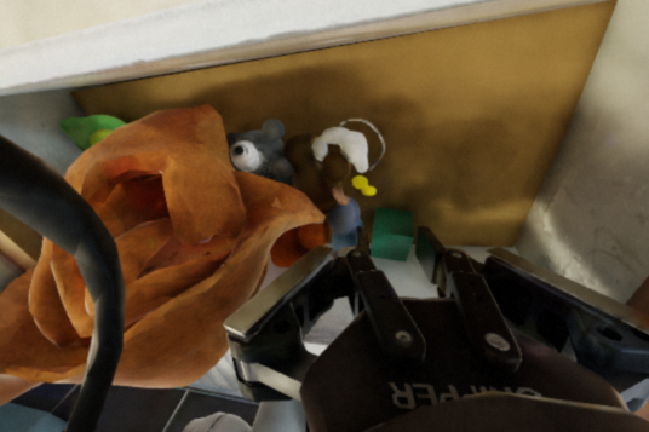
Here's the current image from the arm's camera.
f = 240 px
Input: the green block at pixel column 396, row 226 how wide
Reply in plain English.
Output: Measured across, the green block at pixel column 396, row 226 comes to 29 mm.
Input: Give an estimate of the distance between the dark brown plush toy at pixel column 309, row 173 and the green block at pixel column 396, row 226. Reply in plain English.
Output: As the crow flies, the dark brown plush toy at pixel column 309, row 173 to the green block at pixel column 396, row 226 is 77 mm.
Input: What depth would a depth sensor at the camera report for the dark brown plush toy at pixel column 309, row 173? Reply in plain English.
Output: The scene depth at the dark brown plush toy at pixel column 309, row 173 is 145 mm.
